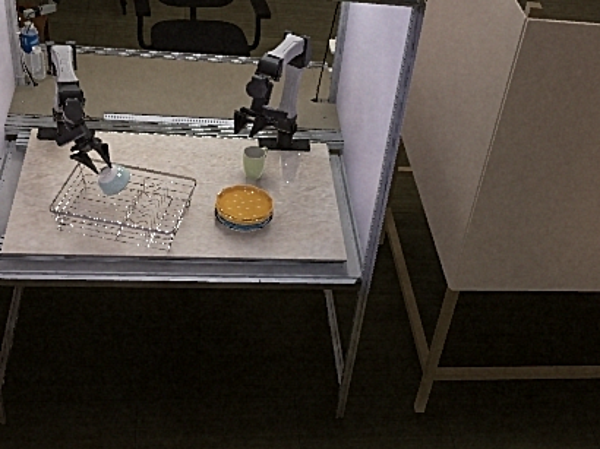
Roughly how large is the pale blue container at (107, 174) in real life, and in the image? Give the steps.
Actual span ~ 9.9 cm
Edges: (98, 179), (130, 179)
Span in the image = 130 - 98 = 32 px
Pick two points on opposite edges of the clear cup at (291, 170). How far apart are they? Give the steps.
Actual span ~ 11.5 cm
Edges: (291, 152), (291, 182)
Span in the image = 182 - 152 = 30 px
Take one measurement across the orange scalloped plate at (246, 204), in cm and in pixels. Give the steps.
Actual span ~ 19.4 cm
Edges: (216, 202), (273, 202)
Span in the image = 273 - 216 = 57 px
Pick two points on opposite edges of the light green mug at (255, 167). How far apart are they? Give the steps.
Actual span ~ 12.4 cm
Edges: (255, 146), (255, 179)
Span in the image = 179 - 146 = 33 px
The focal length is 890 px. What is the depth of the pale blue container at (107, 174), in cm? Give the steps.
Distance from the camera = focal length * actual span / span in the image = 890 * 9.9 / 32 = 275.3 cm
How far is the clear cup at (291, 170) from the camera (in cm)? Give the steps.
Distance from the camera = focal length * actual span / span in the image = 890 * 11.5 / 30 = 341.2 cm
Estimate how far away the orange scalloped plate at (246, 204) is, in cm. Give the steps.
Distance from the camera = focal length * actual span / span in the image = 890 * 19.4 / 57 = 302.9 cm
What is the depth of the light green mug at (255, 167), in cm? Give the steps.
Distance from the camera = focal length * actual span / span in the image = 890 * 12.4 / 33 = 334.4 cm
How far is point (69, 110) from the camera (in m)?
2.691
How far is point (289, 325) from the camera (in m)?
3.794
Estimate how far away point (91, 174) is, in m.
3.038
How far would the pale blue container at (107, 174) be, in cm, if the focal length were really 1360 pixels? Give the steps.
Distance from the camera = focal length * actual span / span in the image = 1360 * 9.9 / 32 = 420.8 cm
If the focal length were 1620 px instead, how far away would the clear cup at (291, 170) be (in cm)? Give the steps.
Distance from the camera = focal length * actual span / span in the image = 1620 * 11.5 / 30 = 621.0 cm
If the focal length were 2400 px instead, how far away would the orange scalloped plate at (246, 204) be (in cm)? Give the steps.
Distance from the camera = focal length * actual span / span in the image = 2400 * 19.4 / 57 = 816.8 cm
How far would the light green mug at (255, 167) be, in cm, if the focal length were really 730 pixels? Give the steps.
Distance from the camera = focal length * actual span / span in the image = 730 * 12.4 / 33 = 274.3 cm
